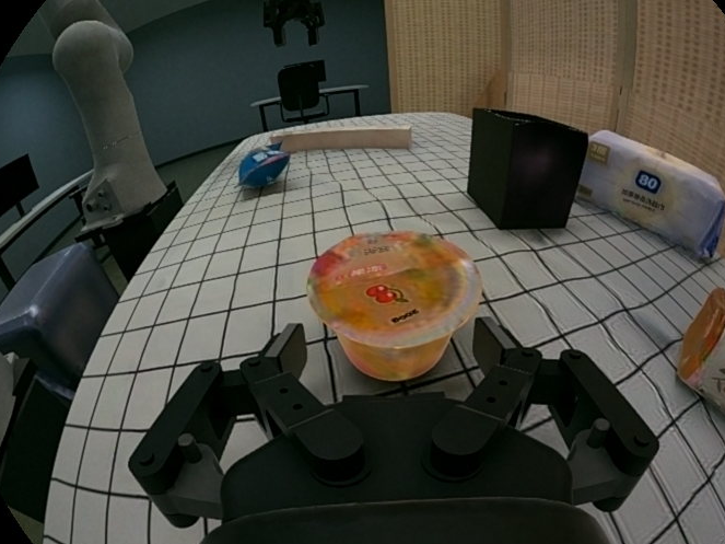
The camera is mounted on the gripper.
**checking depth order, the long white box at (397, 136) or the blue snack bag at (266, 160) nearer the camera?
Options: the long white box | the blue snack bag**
the blue snack bag

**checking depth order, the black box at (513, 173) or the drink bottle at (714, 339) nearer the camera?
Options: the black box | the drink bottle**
the drink bottle

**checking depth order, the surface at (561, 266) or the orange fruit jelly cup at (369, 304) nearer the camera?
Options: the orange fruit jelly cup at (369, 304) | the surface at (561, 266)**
the orange fruit jelly cup at (369, 304)

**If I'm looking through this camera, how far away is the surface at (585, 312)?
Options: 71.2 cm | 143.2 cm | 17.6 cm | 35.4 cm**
17.6 cm

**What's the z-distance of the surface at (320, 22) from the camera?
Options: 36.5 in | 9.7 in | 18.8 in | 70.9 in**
18.8 in

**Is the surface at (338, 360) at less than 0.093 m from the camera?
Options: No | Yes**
No

